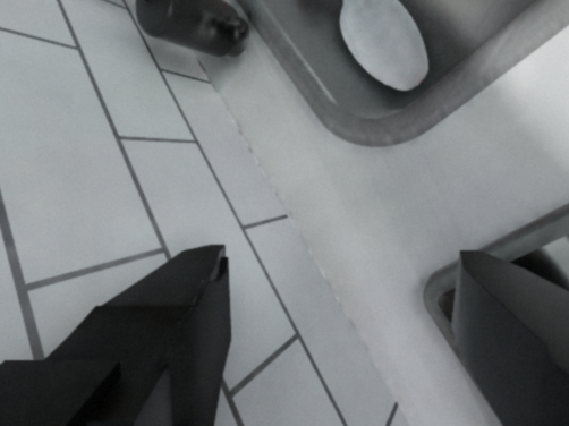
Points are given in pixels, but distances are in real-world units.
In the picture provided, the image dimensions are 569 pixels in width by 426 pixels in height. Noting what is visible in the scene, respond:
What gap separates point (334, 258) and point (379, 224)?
0.029 m

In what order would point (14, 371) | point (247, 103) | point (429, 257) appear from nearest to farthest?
1. point (14, 371)
2. point (429, 257)
3. point (247, 103)

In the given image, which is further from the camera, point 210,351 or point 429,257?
point 429,257

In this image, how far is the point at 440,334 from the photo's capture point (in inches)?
5.14

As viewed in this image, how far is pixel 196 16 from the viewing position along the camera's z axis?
13.2 centimetres

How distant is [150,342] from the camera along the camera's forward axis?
4.4 centimetres

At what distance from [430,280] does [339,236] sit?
44 millimetres

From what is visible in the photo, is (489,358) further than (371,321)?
No

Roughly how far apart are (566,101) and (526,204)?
0.123 feet

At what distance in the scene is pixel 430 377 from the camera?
0.136m

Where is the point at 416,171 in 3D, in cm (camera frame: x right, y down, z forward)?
(5.7, -1.9, 12.4)

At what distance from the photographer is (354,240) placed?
0.147 meters

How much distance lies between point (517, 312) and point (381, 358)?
0.368 ft

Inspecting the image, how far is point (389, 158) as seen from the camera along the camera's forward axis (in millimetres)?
130

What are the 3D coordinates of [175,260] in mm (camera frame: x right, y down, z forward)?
(-21, 8, 64)

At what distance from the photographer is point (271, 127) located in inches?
6.49

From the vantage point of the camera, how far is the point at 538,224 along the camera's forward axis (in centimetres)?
9.9
